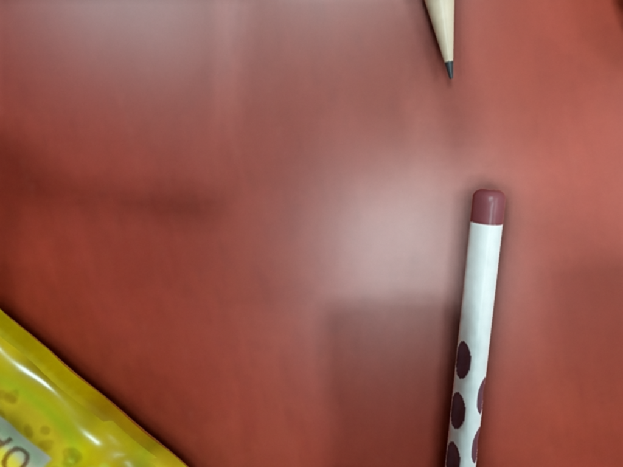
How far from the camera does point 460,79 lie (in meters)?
0.140

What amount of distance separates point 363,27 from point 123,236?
8.1cm

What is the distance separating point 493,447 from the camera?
0.505ft

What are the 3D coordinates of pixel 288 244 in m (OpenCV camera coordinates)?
(-0.006, 0.003, 0.150)

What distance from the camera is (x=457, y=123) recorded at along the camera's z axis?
5.58 inches

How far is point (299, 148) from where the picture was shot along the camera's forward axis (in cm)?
14.6

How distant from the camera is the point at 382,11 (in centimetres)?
13.9

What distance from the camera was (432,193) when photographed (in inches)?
5.70

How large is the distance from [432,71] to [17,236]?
11.6cm

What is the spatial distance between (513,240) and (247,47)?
0.082 m

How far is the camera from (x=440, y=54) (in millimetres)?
140

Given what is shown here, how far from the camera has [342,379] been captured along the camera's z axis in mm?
154

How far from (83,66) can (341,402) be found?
0.110 m

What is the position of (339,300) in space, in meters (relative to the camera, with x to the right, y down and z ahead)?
(0.007, 0.017, 0.151)
